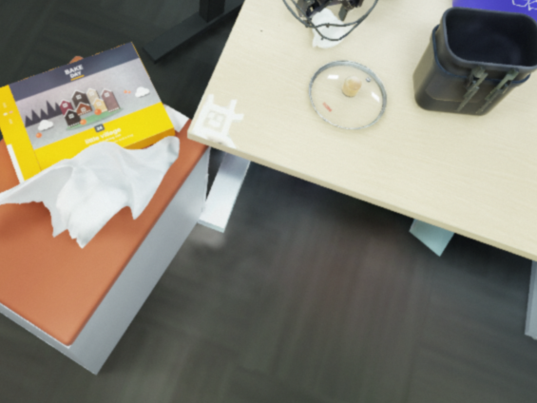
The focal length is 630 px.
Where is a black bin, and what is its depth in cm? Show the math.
Position in the image: (476, 33)
Edge pixels: (482, 98), (491, 10)
Apparent size = √((491 − 482)² + (98 − 10)²) = 88 px
True size ≈ 17.3 cm
Distance from the camera = focal length × true size ÷ apparent size = 630 × 17.3 ÷ 88 = 123.9 cm
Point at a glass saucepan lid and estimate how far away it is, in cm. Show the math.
Position in the image: (337, 93)
Edge pixels: (319, 67), (375, 123)
Apparent size = √((375 − 319)² + (123 − 67)²) = 79 px
True size ≈ 16.8 cm
Distance from the camera = focal length × true size ÷ apparent size = 630 × 16.8 ÷ 79 = 134.0 cm
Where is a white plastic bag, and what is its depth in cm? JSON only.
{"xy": [105, 189], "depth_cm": 109.9}
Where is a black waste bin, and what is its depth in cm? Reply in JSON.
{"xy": [430, 67], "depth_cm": 123.5}
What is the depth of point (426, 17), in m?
1.45
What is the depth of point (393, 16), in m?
1.44
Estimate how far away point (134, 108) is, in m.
1.42
